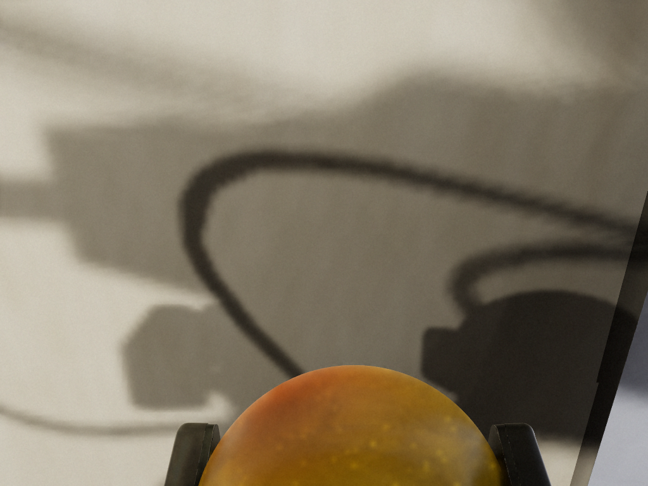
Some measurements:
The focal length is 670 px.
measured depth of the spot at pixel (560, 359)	0.210 m
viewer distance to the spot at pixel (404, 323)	0.203 m
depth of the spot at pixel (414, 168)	0.174 m
